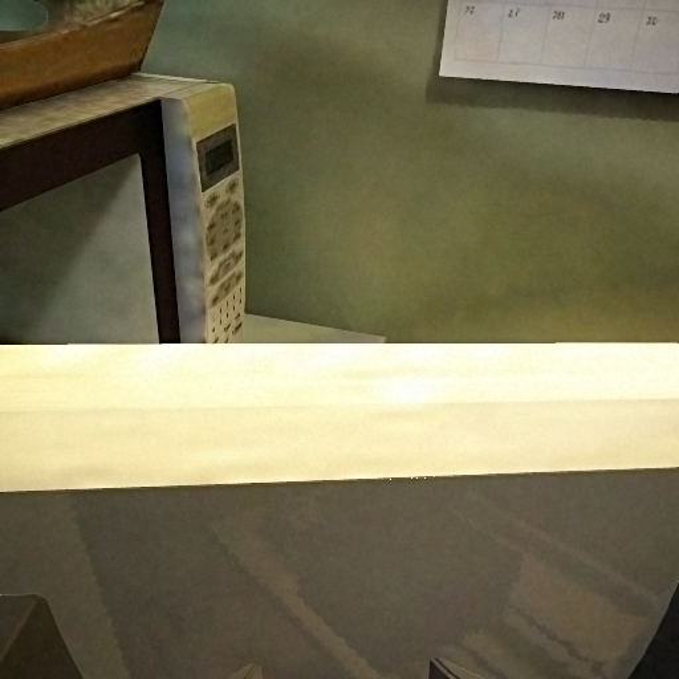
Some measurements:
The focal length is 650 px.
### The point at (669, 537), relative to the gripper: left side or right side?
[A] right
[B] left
[A]

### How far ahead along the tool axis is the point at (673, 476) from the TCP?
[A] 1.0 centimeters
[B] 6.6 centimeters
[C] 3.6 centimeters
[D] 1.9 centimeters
[B]

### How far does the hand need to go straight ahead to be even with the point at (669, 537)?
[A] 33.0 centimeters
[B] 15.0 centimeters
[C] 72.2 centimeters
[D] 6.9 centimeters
[D]

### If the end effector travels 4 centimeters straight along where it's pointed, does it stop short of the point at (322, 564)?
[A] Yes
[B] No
[A]

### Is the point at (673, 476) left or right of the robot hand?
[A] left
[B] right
[B]

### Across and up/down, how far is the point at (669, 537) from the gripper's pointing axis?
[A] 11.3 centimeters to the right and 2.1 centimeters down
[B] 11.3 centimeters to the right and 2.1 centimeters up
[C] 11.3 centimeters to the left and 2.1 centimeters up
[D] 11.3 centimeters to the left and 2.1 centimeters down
[A]

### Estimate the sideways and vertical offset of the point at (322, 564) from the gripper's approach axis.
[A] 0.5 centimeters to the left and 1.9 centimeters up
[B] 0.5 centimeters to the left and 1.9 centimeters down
[B]

